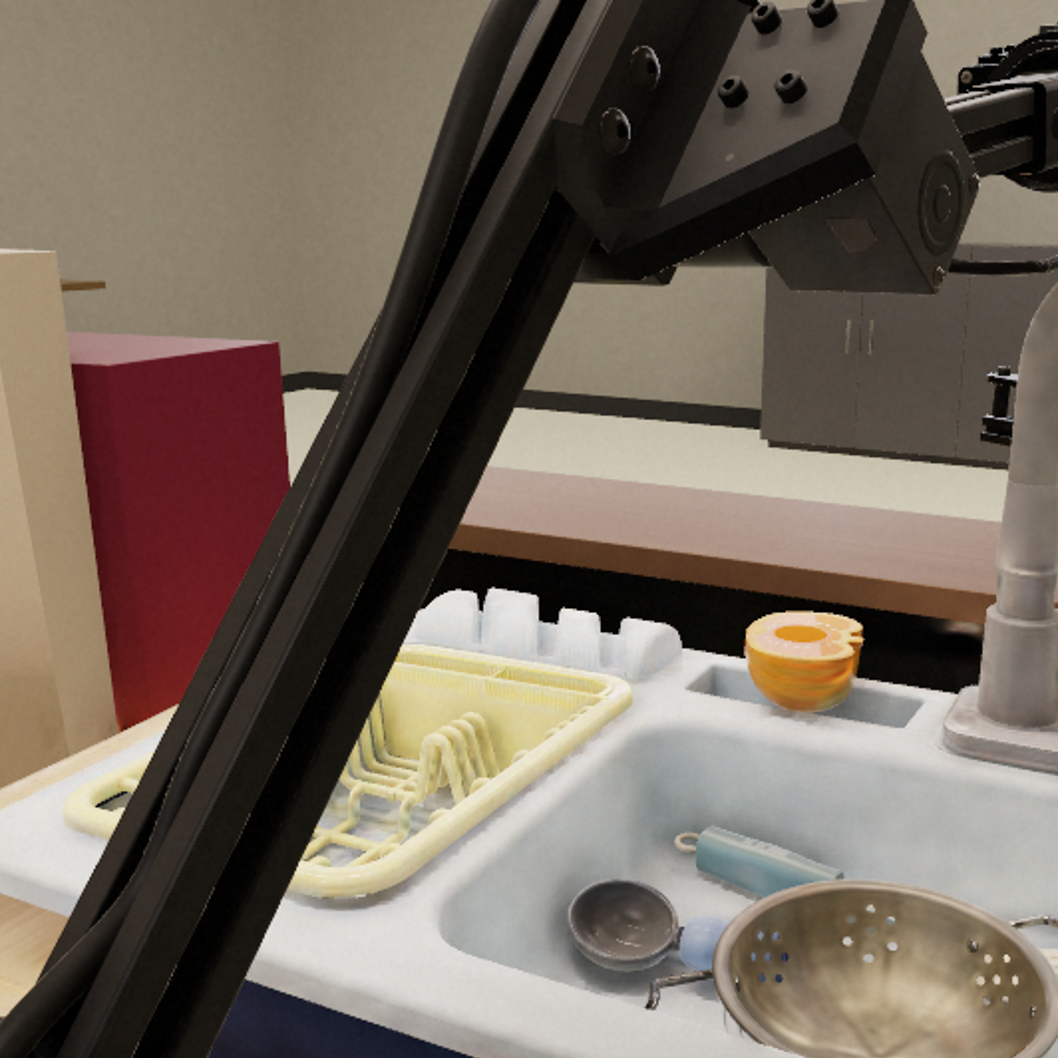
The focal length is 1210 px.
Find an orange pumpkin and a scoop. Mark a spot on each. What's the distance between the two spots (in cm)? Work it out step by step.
Orange pumpkin: at (780, 659), depth ≈ 47.2 cm
Scoop: at (641, 929), depth ≈ 42.7 cm
Offset across the image ≈ 10.7 cm
Depth offset = 47.2 - 42.7 = 4.5 cm
Straight-line distance = √(offset across the image² + depth offset²) = √(10.7² + 4.5²) = 11.6 cm
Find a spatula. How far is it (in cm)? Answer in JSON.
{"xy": [766, 860], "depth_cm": 45.7}
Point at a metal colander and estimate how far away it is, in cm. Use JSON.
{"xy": [929, 1015], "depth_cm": 37.8}
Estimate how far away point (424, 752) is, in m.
0.480
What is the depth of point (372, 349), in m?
0.195
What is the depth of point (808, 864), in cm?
45.4
